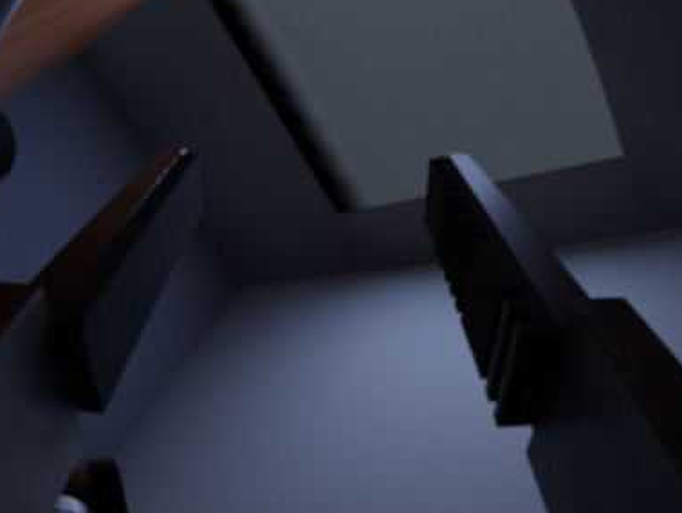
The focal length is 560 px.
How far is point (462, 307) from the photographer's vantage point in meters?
0.071

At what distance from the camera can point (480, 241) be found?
6.6cm

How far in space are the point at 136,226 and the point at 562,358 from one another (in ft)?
0.168

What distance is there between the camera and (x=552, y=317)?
5.1 centimetres

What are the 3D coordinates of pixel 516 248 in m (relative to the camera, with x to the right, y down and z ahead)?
(0.021, -0.001, 0.064)

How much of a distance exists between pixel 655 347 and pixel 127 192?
69mm

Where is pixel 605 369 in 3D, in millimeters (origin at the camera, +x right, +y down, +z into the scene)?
(21, 9, 40)

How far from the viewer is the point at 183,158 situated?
0.302 feet

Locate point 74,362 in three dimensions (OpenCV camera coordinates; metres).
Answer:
(-0.025, 0.011, 0.049)

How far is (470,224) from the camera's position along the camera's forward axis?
71mm

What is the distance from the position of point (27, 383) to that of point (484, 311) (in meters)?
0.047

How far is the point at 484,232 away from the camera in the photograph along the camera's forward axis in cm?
6.9

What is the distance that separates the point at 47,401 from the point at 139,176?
45mm

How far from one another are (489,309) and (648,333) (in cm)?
2.0

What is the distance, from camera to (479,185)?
0.084 meters

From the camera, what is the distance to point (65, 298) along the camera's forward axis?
0.166 feet

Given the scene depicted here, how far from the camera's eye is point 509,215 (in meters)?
0.073

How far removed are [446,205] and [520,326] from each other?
0.035 m
